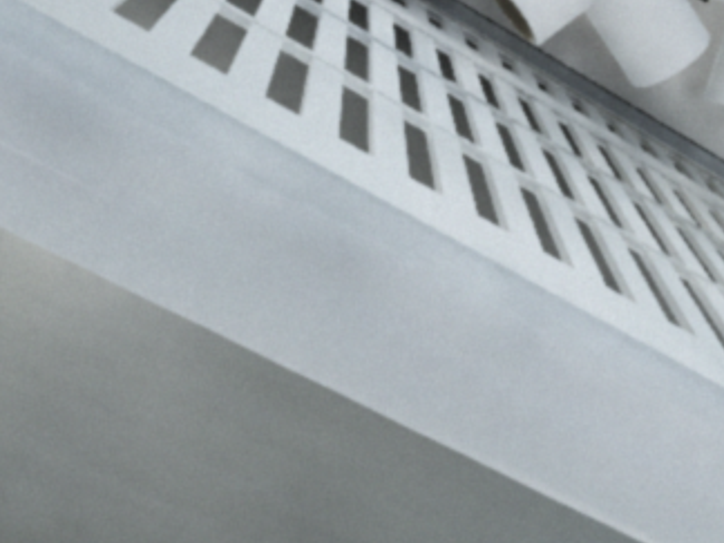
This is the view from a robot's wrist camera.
Input: Check: the point at (269, 211) nearer than 0.2 m to camera?
Output: Yep
Input: Could you figure out which of the point at (418, 141) and the point at (166, 282) is farther away? Use a full sentence.
Output: Of the point at (418, 141) and the point at (166, 282), the more remote from the camera is the point at (418, 141).
Input: Range to the point at (709, 83) in m? Use a full sentence.
Output: The z-distance from the camera to the point at (709, 83) is 0.224 m.
